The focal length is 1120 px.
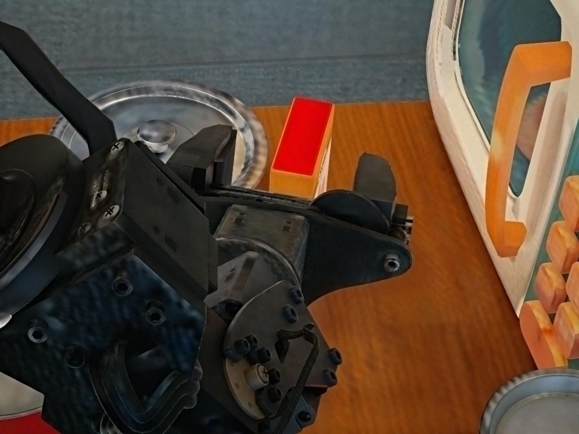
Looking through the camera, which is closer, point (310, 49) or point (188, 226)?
point (188, 226)

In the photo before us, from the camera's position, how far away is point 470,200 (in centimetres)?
52.7

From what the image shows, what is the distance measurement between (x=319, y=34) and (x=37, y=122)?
177 millimetres

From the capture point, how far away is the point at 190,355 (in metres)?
0.26

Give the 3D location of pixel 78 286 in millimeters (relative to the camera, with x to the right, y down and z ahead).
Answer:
(-45, 15, 238)

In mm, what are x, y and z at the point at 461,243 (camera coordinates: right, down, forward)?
(79, 12, 519)

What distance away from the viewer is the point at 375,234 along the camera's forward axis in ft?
1.27

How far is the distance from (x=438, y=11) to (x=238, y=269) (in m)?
0.26

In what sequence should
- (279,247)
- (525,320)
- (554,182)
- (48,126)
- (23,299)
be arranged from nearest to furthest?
(23,299), (279,247), (554,182), (525,320), (48,126)

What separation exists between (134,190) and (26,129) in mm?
336

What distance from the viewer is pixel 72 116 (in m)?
0.29

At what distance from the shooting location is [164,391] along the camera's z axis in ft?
0.83

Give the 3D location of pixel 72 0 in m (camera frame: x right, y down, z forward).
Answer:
(-0.118, -0.118, 0.612)

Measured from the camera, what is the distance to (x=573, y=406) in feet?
1.30

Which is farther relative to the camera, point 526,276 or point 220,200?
point 526,276

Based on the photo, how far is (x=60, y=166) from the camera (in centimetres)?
24.6

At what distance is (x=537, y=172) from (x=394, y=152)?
0.11 m

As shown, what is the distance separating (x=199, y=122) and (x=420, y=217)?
0.371 ft

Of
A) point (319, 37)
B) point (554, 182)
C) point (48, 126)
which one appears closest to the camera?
point (554, 182)

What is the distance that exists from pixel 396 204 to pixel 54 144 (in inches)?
7.27

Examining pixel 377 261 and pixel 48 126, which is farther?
pixel 48 126

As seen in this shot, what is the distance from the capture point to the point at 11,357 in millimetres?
252

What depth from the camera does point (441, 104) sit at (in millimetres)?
554
